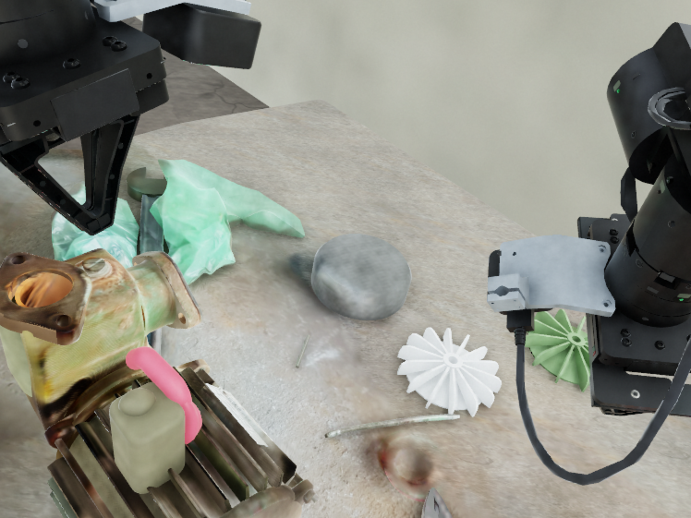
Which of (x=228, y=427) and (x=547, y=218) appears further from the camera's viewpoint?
(x=547, y=218)

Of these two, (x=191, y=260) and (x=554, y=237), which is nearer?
(x=554, y=237)

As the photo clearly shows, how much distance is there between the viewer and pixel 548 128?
1.644 m

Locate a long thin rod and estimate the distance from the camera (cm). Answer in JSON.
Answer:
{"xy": [388, 422], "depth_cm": 52.8}

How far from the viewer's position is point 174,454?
315 mm

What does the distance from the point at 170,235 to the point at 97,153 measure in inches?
14.82

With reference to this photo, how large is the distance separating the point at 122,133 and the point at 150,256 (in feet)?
0.460

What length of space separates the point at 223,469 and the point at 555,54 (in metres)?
1.535

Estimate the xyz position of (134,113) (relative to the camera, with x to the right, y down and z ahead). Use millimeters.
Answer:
(-84, -58, 230)

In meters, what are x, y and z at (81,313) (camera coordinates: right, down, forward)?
(-0.149, 0.031, 0.328)

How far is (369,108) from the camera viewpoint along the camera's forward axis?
6.897 feet

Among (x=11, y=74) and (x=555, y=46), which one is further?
(x=555, y=46)

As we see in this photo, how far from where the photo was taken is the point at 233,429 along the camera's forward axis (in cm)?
36.3

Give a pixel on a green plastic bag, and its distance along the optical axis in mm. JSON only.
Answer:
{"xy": [203, 222], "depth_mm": 636}

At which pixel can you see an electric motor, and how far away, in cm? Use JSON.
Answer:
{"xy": [139, 424], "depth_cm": 29.9}

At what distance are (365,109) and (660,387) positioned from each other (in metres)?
1.875

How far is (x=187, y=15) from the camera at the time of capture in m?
0.250

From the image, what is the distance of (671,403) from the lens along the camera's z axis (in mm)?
247

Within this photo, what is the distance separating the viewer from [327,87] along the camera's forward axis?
2.221m

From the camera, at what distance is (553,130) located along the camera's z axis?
163.5cm

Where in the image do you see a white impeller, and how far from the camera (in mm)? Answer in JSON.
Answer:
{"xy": [437, 364], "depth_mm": 579}
